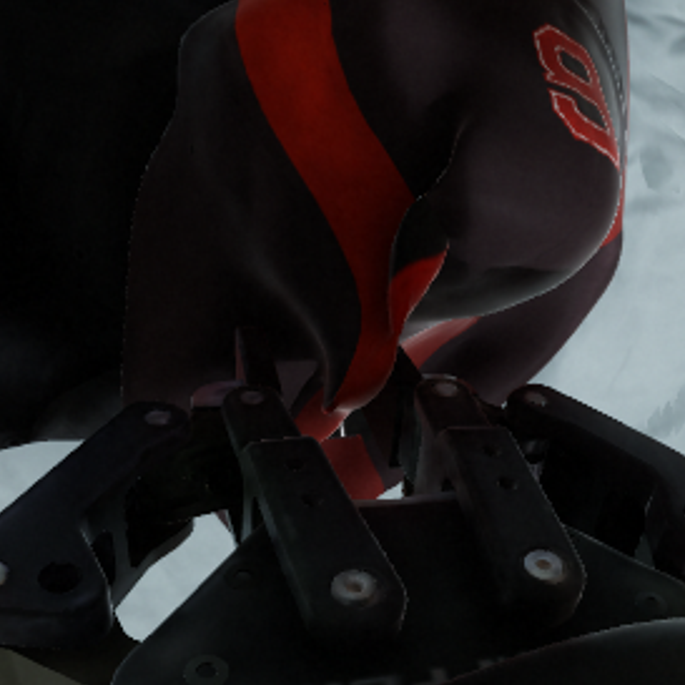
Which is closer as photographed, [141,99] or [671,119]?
[141,99]

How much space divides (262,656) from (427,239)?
3.62 inches

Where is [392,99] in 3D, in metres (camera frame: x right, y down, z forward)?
(0.014, -0.058, 0.151)

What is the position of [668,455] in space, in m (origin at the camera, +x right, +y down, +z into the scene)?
(0.062, 0.021, 0.113)

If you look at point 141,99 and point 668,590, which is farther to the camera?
point 141,99

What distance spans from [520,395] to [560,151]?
54mm

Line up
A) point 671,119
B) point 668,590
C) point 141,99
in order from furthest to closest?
point 671,119
point 141,99
point 668,590

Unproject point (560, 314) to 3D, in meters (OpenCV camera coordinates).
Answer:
(0.088, -0.011, 0.254)

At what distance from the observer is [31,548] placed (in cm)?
7.9

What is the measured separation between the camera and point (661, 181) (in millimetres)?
276

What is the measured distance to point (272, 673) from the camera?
6.8 cm

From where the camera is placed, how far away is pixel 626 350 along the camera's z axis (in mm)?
309

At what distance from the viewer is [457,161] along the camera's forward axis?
0.445 feet

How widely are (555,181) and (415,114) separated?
0.127ft

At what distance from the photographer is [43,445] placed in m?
0.237

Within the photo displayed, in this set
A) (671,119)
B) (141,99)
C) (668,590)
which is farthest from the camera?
(671,119)

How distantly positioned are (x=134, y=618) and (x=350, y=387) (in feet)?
0.713

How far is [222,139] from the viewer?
13.8 cm

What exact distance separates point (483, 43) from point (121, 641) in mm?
156

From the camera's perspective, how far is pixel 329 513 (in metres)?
0.087

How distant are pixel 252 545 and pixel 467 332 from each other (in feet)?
0.638

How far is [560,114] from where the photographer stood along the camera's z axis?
14.4cm
